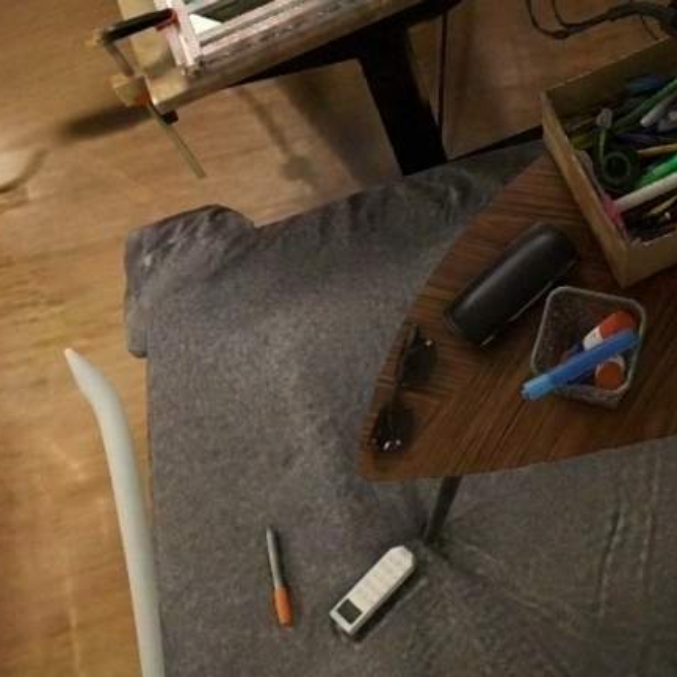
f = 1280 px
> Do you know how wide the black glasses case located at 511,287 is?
0.06 meters.
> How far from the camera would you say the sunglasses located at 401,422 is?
1.35 meters.
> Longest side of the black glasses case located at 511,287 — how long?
0.16 meters.
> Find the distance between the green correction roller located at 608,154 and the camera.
1.34 meters.
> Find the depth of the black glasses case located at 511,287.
1.34 meters.
